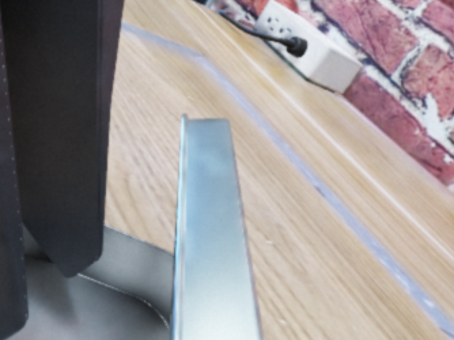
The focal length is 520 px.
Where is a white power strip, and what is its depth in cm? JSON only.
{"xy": [314, 65], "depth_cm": 60.1}
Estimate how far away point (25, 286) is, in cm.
9.7
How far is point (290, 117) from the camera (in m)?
0.440
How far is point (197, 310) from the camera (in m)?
0.065
